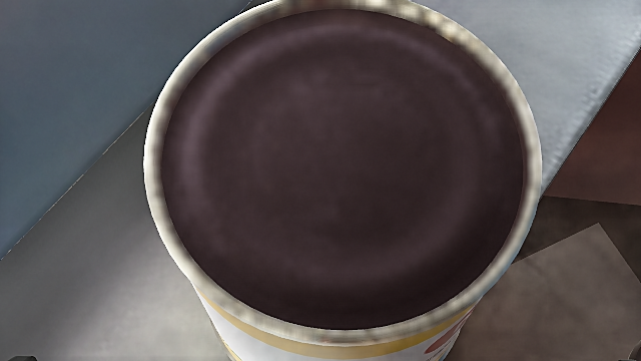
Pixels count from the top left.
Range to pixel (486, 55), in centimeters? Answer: It's roughly 14.4 cm from the lens.
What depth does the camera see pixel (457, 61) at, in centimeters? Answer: Maybe 14.7 cm.
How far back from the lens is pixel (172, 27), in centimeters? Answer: 19.1 cm from the camera.
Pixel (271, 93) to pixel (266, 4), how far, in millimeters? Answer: approx 20 mm
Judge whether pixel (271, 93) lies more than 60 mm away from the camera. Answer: yes
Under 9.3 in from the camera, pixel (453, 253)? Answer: yes
